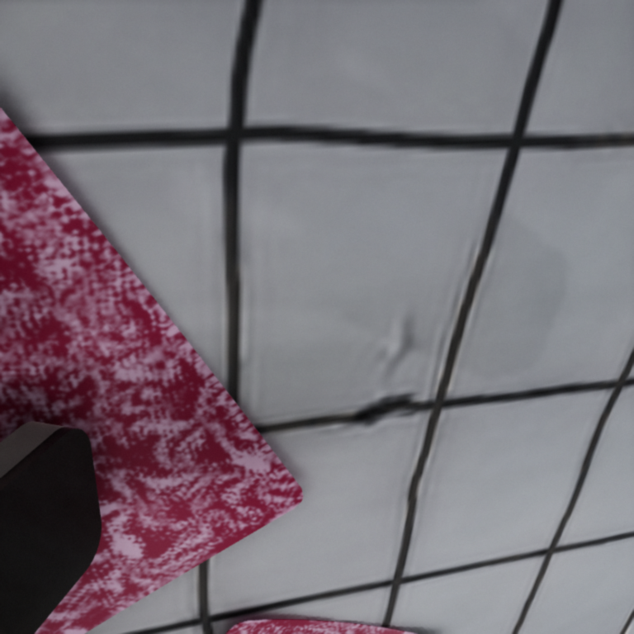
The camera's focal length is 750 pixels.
Input: Pixel (398, 595) and pixel (233, 306): which of them is farther from the lens?
(1) pixel (398, 595)
(2) pixel (233, 306)
Output: 1
Input: Depth of pixel (453, 444) from the viewer?
(1) 3.0 in
(2) 5.3 in
Output: 2
Input: Tell me the distance from the viewpoint to pixel (300, 27).
(1) 5.6 in
(2) 3.4 in
(3) 15.3 in
(4) 9.2 in
Output: 2
Input: Depth to pixel (496, 484), please.
(1) 5.8 in
(2) 9.6 in
Output: 1
Input: Is pixel (568, 531) at less than 10 in from the camera?
(1) No
(2) Yes
Output: 2
Input: How far away does pixel (262, 139) sit from the point where this was shot?
(1) 1.9 in
(2) 7.0 in
(3) 3.6 in
(4) 1.0 in
Output: 3
Input: Next, the distance between pixel (300, 27) and pixel (568, 531).
(1) 1.0 in
(2) 3.0 in
(3) 5.0 in
(4) 1.7 in
Output: 3
Input: Estimate the distance that separates pixel (398, 595) and pixel (233, 306).
(1) 2.2 in
(2) 3.4 in
Output: 2
